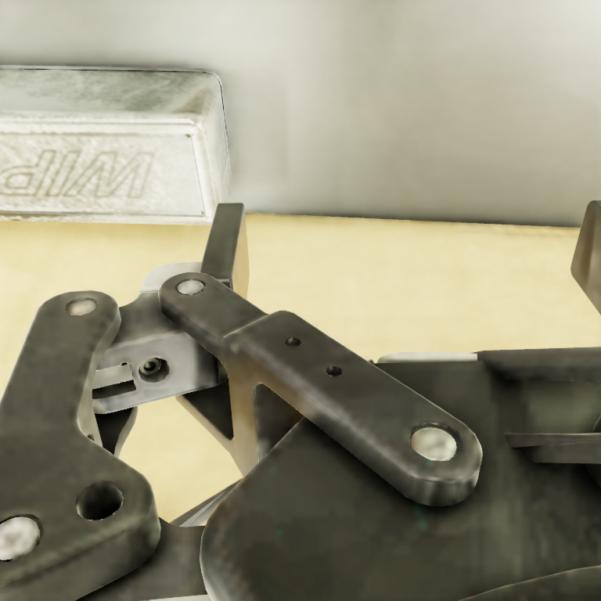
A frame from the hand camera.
Who is nearer to the camera, the spot at pixel <361, 443> or the spot at pixel <206, 505>? The spot at pixel <361, 443>
Who is nearer to the camera, the spot at pixel <320, 417> or the spot at pixel <227, 300>? The spot at pixel <320, 417>
Who is nearer to the camera, the spot at pixel <463, 508> or the spot at pixel <296, 23>? The spot at pixel <463, 508>
